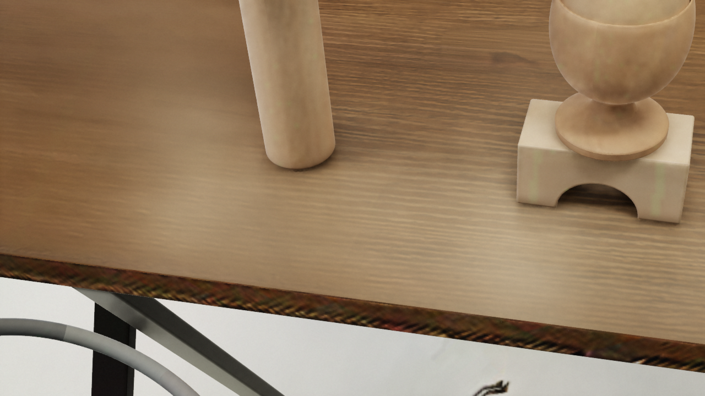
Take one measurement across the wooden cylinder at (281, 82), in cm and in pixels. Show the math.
Actual size ≈ 2.9 cm
Opposite edges: (254, 86), (327, 77)
Size in the image = √((327 - 254)² + (86 - 77)²) = 74 px
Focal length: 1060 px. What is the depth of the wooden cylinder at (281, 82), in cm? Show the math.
Distance from the camera = focal length × actual size / size in the image = 1060 × 2.9 / 74 = 41.5 cm
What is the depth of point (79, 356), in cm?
130.4
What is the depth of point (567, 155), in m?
0.386
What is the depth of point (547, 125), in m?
0.396
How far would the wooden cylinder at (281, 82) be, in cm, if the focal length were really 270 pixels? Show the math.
Distance from the camera = focal length × actual size / size in the image = 270 × 2.9 / 74 = 10.6 cm
